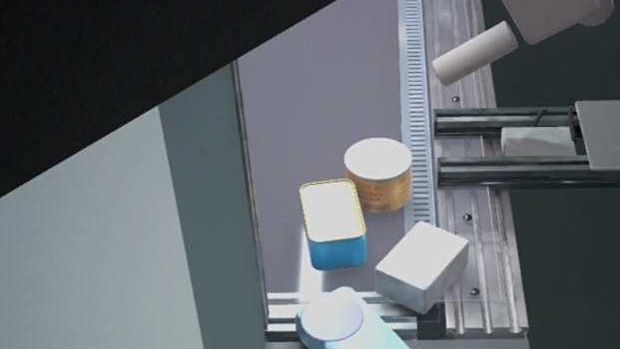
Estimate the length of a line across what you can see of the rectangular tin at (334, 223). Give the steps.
Actual size: about 6.9 cm
Edges: (304, 228), (364, 220)
Size in pixels = sqrt((364 - 304)^2 + (228 - 220)^2) = 61 px
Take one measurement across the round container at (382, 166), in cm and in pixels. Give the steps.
Actual size: about 9.5 cm
Edges: (378, 138), (378, 212)
Size in pixels = 212 - 138 = 74 px
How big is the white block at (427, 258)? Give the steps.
Actual size: about 10.3 cm
Edges: (392, 299), (450, 233)
Size in pixels = sqrt((450 - 392)^2 + (299 - 233)^2) = 88 px
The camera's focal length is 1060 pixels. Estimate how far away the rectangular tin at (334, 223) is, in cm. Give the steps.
Depth = focal length * actual size / size in pixels = 1060 * 6.9 / 61 = 119.9 cm
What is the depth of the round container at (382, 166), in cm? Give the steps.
Depth = focal length * actual size / size in pixels = 1060 * 9.5 / 74 = 136.1 cm
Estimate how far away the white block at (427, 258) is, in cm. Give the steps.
Depth = focal length * actual size / size in pixels = 1060 * 10.3 / 88 = 124.1 cm
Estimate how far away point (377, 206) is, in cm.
128.0
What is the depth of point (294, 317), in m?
1.171
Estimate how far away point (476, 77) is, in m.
1.520
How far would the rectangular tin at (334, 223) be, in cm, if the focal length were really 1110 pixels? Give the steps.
Depth = focal length * actual size / size in pixels = 1110 * 6.9 / 61 = 125.6 cm
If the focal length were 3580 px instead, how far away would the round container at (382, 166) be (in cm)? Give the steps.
Depth = focal length * actual size / size in pixels = 3580 * 9.5 / 74 = 459.6 cm
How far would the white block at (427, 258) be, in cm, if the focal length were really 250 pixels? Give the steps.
Depth = focal length * actual size / size in pixels = 250 * 10.3 / 88 = 29.3 cm
